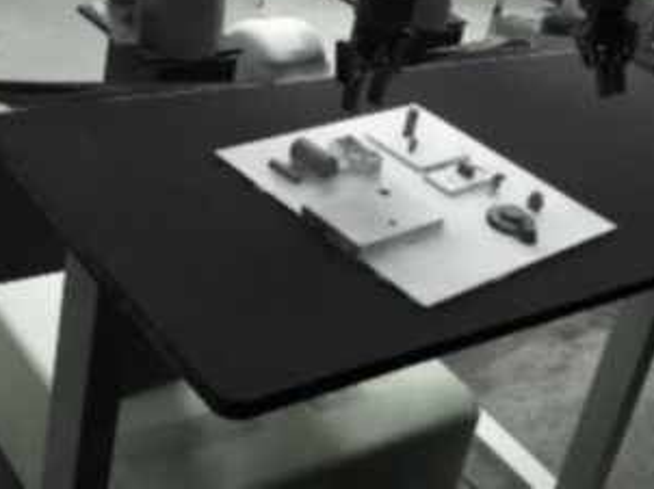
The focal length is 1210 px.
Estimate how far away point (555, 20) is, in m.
3.304
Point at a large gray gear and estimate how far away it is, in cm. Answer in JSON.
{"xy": [518, 223], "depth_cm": 154.3}
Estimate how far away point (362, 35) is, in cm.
150.2
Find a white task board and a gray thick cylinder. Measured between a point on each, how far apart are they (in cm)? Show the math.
White task board: at (390, 223), depth ≈ 147.3 cm
Gray thick cylinder: at (319, 159), depth ≈ 154.1 cm
Offset across the image ≈ 12.1 cm
Depth offset = 154.1 − 147.3 = 6.8 cm
Straight-line distance = √(offset across the image² + depth offset²) = √(12.1² + 6.8²) = 13.9 cm
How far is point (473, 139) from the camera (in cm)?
176.5
